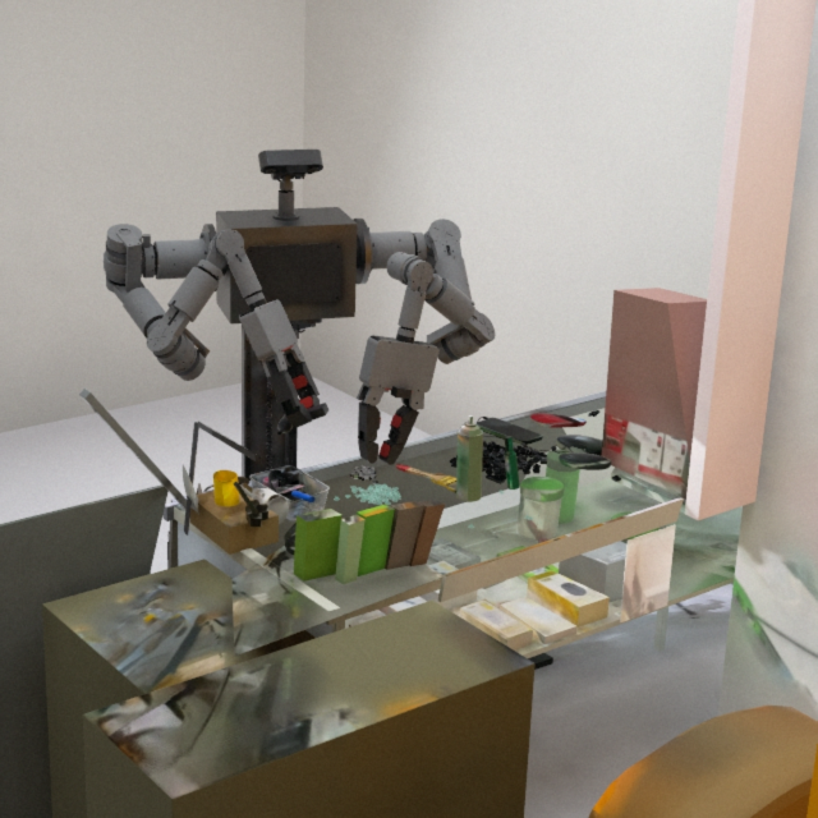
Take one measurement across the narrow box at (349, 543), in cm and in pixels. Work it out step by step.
True span ≈ 14.7 cm
Edges: (344, 583), (353, 515)
Span in the image = √((353 - 344)² + (583 - 515)²) = 69 px
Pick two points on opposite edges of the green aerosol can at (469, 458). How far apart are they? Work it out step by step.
True span ≈ 20.7 cm
Edges: (468, 502), (470, 415)
Span in the image = √((470 - 468)² + (502 - 415)²) = 87 px
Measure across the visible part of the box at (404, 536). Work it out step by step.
True span ≈ 14.6 cm
Edges: (401, 567), (408, 502)
Span in the image = √((408 - 401)² + (567 - 502)²) = 65 px
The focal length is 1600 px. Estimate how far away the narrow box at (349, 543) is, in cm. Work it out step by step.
Distance from the camera = focal length · true span / span in the image = 1600 · 14.7 / 69 = 340.9 cm
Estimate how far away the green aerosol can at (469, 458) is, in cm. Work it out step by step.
Distance from the camera = focal length · true span / span in the image = 1600 · 20.7 / 87 = 380.7 cm
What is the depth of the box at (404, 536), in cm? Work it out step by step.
Distance from the camera = focal length · true span / span in the image = 1600 · 14.6 / 65 = 359.4 cm
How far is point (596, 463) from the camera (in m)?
3.96
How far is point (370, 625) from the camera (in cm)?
320.2
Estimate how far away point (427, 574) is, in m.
3.38
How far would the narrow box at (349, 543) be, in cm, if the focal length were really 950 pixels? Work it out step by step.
Distance from the camera = focal length · true span / span in the image = 950 · 14.7 / 69 = 202.4 cm
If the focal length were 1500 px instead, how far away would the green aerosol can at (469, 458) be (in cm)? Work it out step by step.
Distance from the camera = focal length · true span / span in the image = 1500 · 20.7 / 87 = 356.9 cm
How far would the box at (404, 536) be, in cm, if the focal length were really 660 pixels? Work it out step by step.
Distance from the camera = focal length · true span / span in the image = 660 · 14.6 / 65 = 148.2 cm
